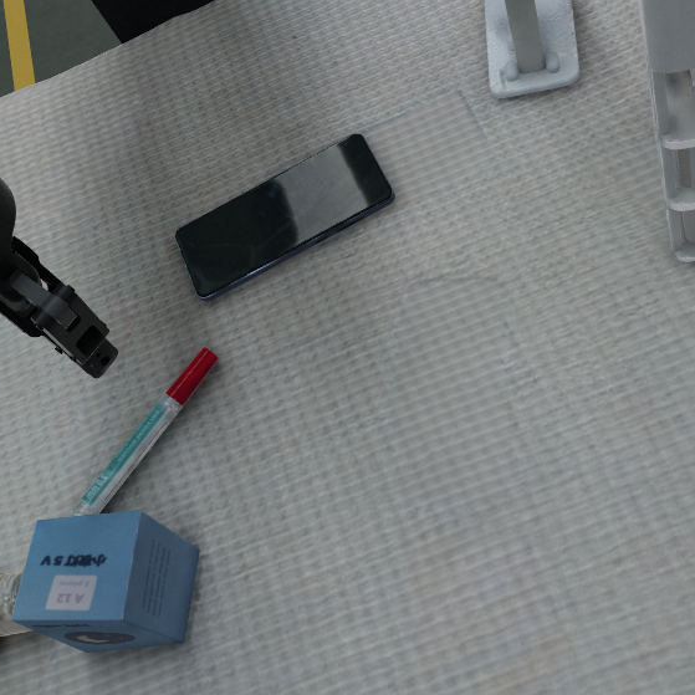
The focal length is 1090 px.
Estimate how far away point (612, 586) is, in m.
0.626
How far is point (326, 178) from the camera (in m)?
0.824
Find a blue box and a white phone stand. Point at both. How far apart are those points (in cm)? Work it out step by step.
Blue box: at (137, 601), depth ≈ 63.6 cm
White phone stand: at (542, 61), depth ≈ 80.0 cm
Difference in the image plane ≈ 44.4 cm
Depth difference = 80.0 - 63.6 = 16.4 cm
Total distance = sqrt(difference in the image plane^2 + depth difference^2) = sqrt(44.4^2 + 16.4^2) = 47.3 cm
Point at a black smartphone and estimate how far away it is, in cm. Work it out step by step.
Position in the image: (220, 244)
Opposite edges: (186, 268), (379, 165)
Size in the image = sqrt((379 - 186)^2 + (268 - 165)^2) = 219 px
Actual size ≈ 16.5 cm
Depth = focal length * actual size / size in the image = 1090 * 16.5 / 219 = 82.1 cm
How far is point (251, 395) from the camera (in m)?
0.762
